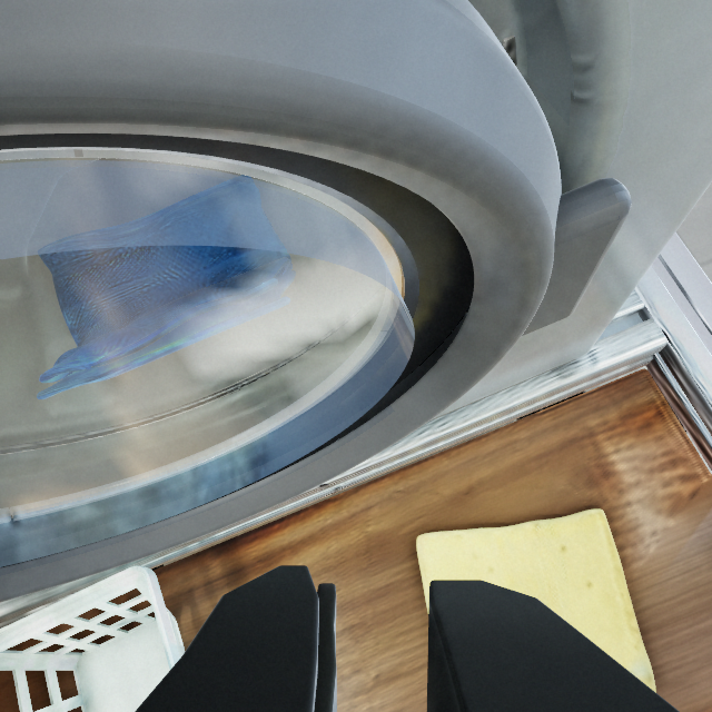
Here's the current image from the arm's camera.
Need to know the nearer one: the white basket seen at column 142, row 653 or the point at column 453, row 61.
the point at column 453, row 61

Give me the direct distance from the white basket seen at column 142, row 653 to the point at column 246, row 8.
0.355m

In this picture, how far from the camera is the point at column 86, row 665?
0.332m

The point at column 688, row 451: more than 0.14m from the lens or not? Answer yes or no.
yes

